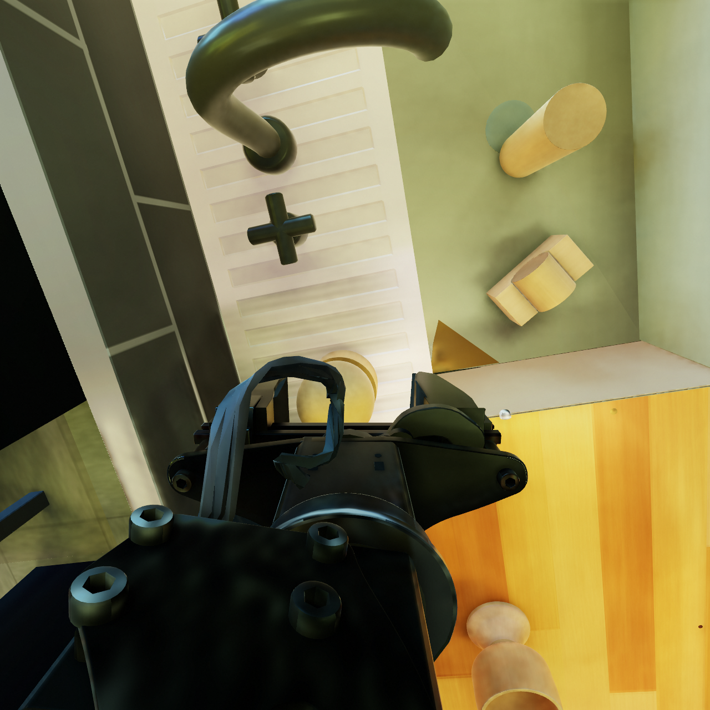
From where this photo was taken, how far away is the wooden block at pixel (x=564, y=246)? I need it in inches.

approx. 10.6 inches

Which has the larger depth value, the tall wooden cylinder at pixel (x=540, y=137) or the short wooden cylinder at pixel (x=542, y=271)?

the short wooden cylinder

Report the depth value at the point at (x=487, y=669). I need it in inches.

approx. 9.2 inches

